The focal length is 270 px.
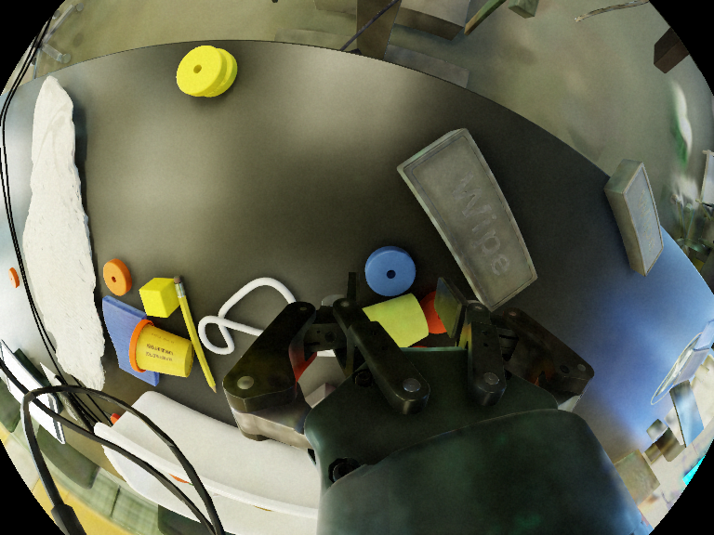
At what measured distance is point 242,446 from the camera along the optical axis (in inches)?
9.97

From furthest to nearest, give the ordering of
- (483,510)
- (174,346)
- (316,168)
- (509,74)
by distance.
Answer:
(509,74), (174,346), (316,168), (483,510)

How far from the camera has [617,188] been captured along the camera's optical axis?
158 millimetres

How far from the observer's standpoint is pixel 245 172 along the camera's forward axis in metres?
0.173

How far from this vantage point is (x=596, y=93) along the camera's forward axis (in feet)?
2.274

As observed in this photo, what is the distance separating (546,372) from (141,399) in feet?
1.285

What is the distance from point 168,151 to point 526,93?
1119 millimetres

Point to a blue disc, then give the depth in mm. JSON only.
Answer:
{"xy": [387, 280], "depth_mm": 194}

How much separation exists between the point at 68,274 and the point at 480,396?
36.3cm

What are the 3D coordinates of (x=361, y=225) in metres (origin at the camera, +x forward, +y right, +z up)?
(0.190, 0.003, 0.030)

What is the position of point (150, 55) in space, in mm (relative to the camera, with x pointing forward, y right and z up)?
(128, -169, 174)

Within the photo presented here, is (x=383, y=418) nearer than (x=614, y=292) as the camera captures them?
Yes

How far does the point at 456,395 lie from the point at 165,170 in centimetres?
23.6

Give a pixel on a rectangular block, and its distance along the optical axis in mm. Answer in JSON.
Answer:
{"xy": [631, 214], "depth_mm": 157}

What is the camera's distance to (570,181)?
175mm

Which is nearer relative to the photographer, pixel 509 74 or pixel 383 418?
pixel 383 418

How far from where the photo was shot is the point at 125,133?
0.152 meters

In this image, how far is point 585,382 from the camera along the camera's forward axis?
2.84 inches

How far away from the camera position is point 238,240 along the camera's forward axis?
0.192 meters
